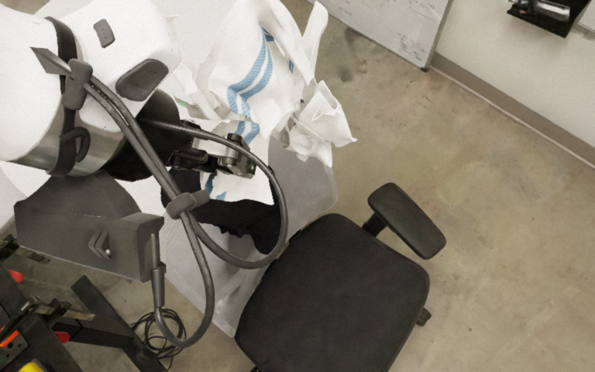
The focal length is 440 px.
Pixel (162, 208) appears at a camera distance of 3 ft.
The Euclidean distance from the white cloth seen at (296, 117) to pixel (135, 148) measures 1 ft.
A string stretched from pixel (499, 276) to pixel (590, 320) would measure 1 ft.
From the lens, pixel (458, 62) is about 6 ft away.
In camera coordinates, pixel (345, 55) has a depth of 7 ft.
From where the picture was taken, pixel (590, 320) is about 5 ft away.
The segment joining pixel (162, 208) and pixel (458, 62) has a length of 5 ft.
A string stretched from pixel (537, 291) to pixel (345, 55) would measure 4 ft.
